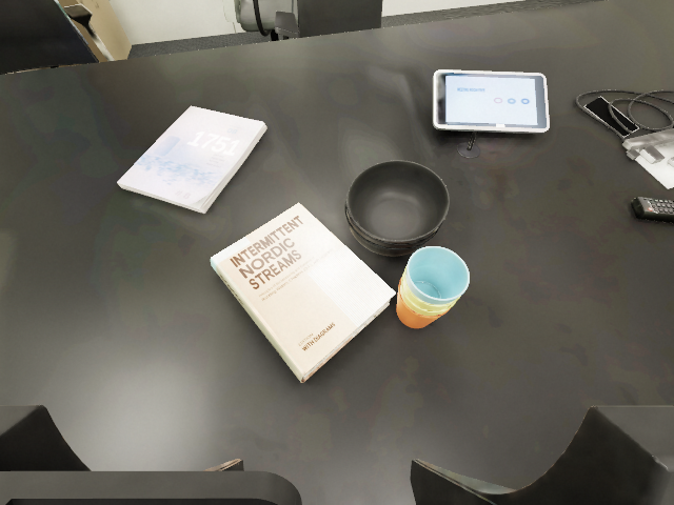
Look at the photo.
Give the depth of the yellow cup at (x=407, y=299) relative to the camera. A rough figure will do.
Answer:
The depth is 41 cm.
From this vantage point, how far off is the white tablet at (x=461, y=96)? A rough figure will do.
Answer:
It's about 72 cm away.
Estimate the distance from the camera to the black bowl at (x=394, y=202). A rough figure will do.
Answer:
Its depth is about 59 cm.
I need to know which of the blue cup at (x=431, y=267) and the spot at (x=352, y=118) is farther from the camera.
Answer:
The spot at (x=352, y=118).
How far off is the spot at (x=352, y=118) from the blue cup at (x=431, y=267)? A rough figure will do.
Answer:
My estimate is 51 cm.
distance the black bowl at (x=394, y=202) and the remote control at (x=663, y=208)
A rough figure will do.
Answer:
Close to 53 cm.
